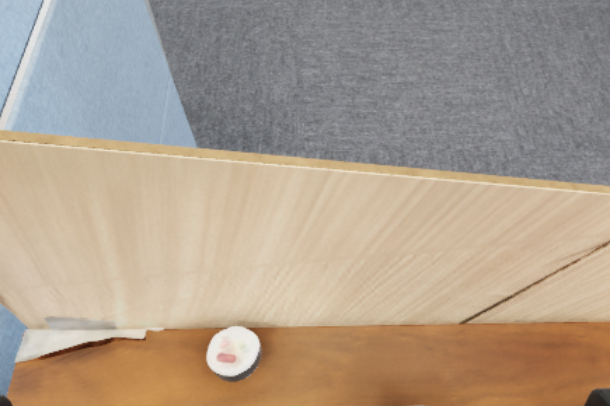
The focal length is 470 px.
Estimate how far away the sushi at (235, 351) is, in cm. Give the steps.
Physical size ≈ 3.5 cm
Endpoints: (214, 372), (254, 333)
Apparent size = √((254 − 214)² + (372 − 333)²) = 56 px
Depth = focal length × physical size ÷ apparent size = 470 × 3.5 ÷ 56 = 29.4 cm
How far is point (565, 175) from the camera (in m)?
1.28
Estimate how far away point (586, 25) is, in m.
1.57
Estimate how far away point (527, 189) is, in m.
0.19
